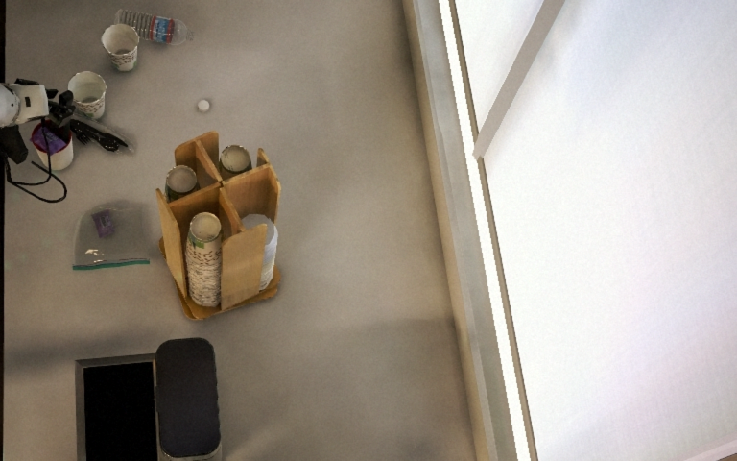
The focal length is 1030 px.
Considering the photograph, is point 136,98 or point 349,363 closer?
point 349,363

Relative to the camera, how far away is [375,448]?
7.518 feet

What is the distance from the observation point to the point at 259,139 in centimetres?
254.0

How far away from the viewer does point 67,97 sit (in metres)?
2.269

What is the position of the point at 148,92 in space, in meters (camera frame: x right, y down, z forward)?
(-0.548, -0.342, 2.549)

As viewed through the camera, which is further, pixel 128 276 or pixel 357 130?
pixel 357 130

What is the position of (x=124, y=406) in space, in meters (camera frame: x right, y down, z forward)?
(-0.584, 0.421, 2.453)

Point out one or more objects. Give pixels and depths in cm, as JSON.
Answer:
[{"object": "wooden cup dispenser", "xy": [244, 207], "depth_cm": 214.0}, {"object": "paper cup", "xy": [89, 102], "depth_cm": 250.7}, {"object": "clear zip bag", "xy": [123, 231], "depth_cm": 238.4}, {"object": "white mug", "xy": [58, 159], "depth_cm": 238.3}, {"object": "metallic container", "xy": [191, 415], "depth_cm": 205.0}, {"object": "wrapped black cutlery", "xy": [119, 147], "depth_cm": 246.7}]

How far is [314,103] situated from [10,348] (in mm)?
937

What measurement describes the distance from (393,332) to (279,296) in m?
0.280

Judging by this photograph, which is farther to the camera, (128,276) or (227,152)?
(128,276)

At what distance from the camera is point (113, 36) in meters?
2.513

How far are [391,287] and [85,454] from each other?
782mm

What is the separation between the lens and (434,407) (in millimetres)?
2343

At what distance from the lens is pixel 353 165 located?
254.6 cm

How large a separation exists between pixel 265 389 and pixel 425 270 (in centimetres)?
47.9

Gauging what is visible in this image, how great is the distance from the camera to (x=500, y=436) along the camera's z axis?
7.328 ft

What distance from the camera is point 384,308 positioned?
241.7 centimetres
